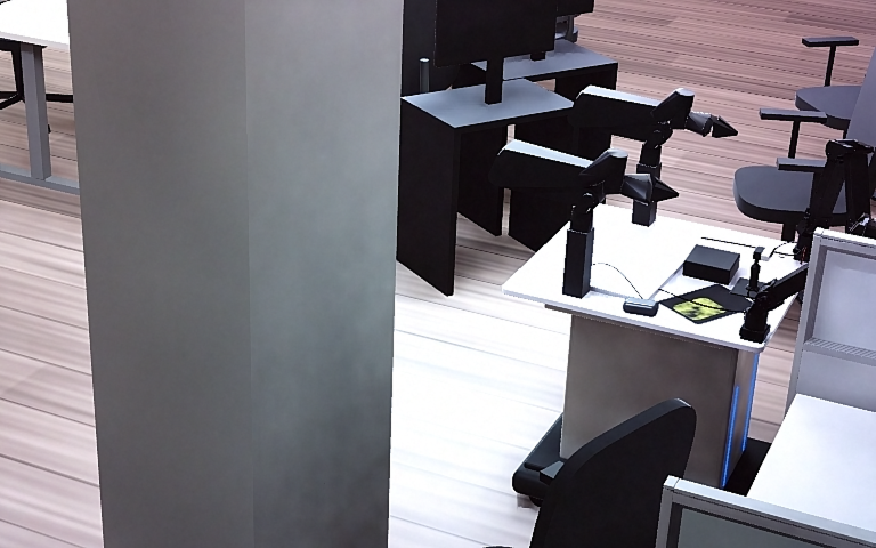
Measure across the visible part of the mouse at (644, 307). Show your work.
True size ≈ 10.0 cm
Opposite edges: (623, 303), (659, 310)
Size in the image = √((659 − 623)² + (310 − 303)²) = 37 px
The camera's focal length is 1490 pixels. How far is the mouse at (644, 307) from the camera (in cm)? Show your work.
Depth = focal length × true size ÷ size in the image = 1490 × 10.0 ÷ 37 = 402.7 cm
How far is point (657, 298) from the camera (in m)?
4.219
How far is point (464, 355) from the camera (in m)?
5.480
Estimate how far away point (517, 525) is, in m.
4.498
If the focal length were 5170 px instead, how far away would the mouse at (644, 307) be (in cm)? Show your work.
Depth = focal length × true size ÷ size in the image = 5170 × 10.0 ÷ 37 = 1397.3 cm
